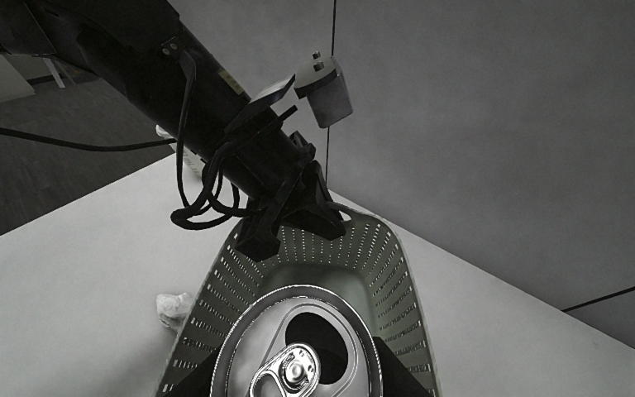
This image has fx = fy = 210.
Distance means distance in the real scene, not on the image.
From pixel x=242, y=290 to pixel x=185, y=370 it is 7.6 centimeters.
From the viewpoint of this photo, pixel x=188, y=346 is 13.9 centimeters away.
Seen from the camera, pixel x=390, y=40 lies at a depth of 22.9 centimeters.
Depth-wise, of pixel x=379, y=159 and pixel x=512, y=43, the nearer is pixel x=512, y=43.
When pixel x=76, y=268 and pixel x=242, y=290 are compared by distance to the camera, the closer is pixel x=242, y=290.
